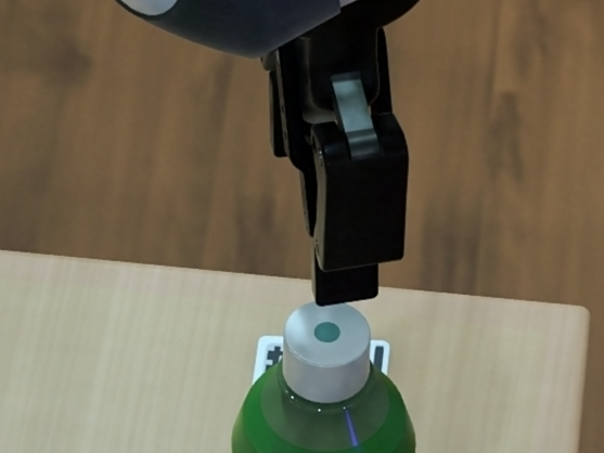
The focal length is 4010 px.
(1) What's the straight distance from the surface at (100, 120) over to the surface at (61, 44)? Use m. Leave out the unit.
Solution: 0.06
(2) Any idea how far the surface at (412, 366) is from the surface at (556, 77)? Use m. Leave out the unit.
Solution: 0.74
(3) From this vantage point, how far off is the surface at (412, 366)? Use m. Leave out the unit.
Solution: 1.63
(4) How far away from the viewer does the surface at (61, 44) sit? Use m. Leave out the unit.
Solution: 2.36
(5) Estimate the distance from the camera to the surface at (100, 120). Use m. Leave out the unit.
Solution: 2.32
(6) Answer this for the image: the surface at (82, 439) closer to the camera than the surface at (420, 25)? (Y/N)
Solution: Y
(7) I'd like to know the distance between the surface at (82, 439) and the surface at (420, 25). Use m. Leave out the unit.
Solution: 0.82
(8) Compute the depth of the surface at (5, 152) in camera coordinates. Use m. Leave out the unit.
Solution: 2.30
